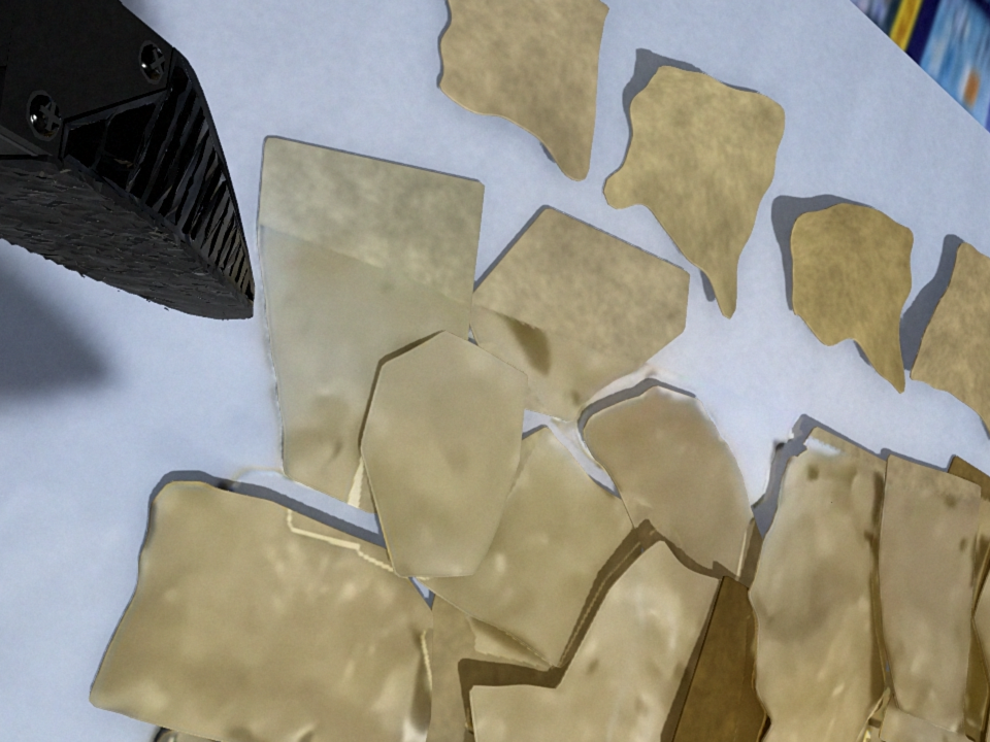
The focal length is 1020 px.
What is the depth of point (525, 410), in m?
0.37
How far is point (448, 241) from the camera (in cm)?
35.8
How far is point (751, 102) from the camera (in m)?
0.44
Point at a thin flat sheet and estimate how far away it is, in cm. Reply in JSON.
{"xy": [418, 477], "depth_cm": 33.6}
